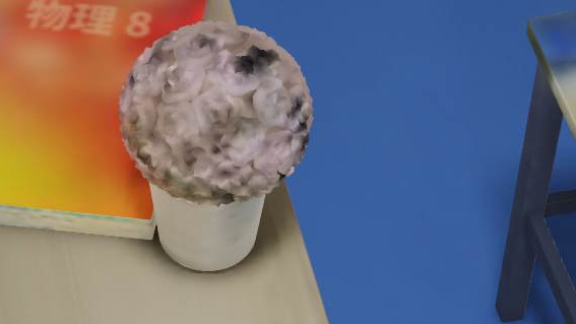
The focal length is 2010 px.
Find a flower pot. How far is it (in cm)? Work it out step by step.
Pixel: (214, 140)
Endpoints: (140, 171), (312, 106)
Span in pixels = sqrt((312 - 140)**2 + (171 - 106)**2) = 184 px
Real span ~ 11.4 cm
Depth = focal length * real span / span in pixels = 2010 * 11.4 / 184 = 124.5 cm
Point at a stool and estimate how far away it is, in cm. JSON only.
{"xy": [552, 67], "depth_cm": 184.8}
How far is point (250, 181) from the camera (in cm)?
122.7
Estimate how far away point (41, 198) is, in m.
1.336
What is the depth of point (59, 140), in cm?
137.0
